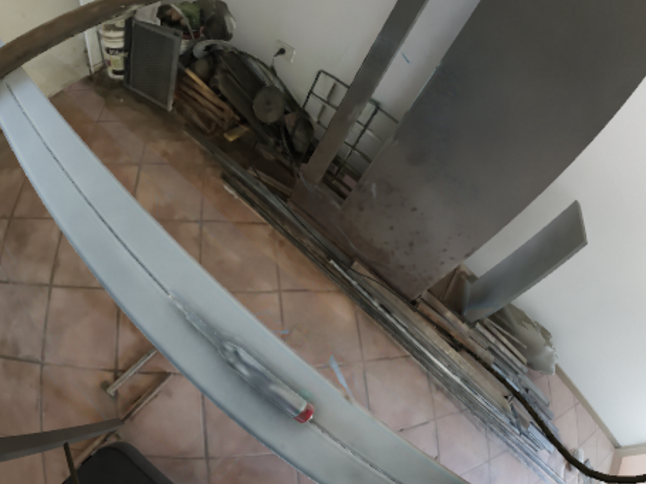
In camera coordinates, the spot at (x=335, y=378) has a depth of 1.132 m.
In camera coordinates, the spot at (x=138, y=288) has a depth of 0.196 m.
Comparing how far the spot at (x=141, y=294) and the spot at (x=548, y=337) are from the camera, the farther is the spot at (x=548, y=337).
